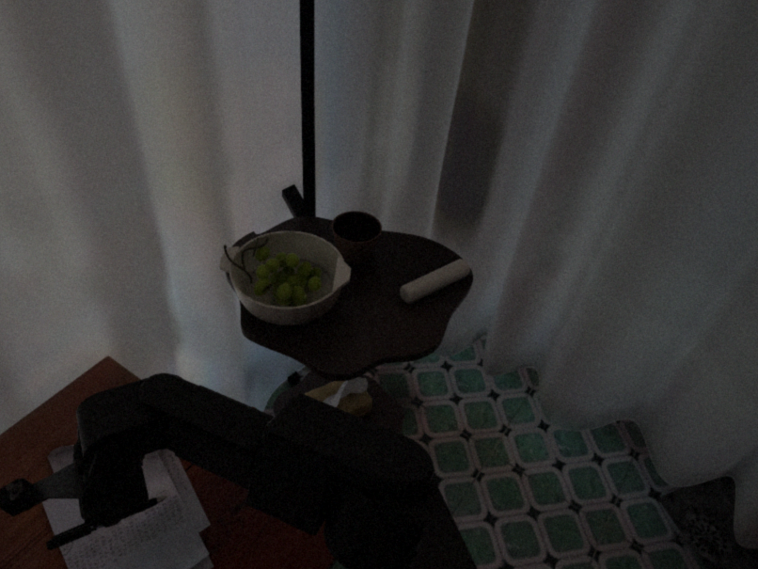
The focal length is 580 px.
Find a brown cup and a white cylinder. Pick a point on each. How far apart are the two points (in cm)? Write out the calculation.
Brown cup: pixel (356, 240), depth ≈ 94.8 cm
White cylinder: pixel (454, 268), depth ≈ 96.6 cm
Offset in the image plane ≈ 16.8 cm
Depth offset = 96.6 − 94.8 = 1.8 cm
Distance = √(offset in the image plane² + depth offset²) = √(16.8² + 1.8²) = 16.9 cm
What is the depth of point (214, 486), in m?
0.821
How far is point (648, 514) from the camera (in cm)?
137.9
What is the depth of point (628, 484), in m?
1.432
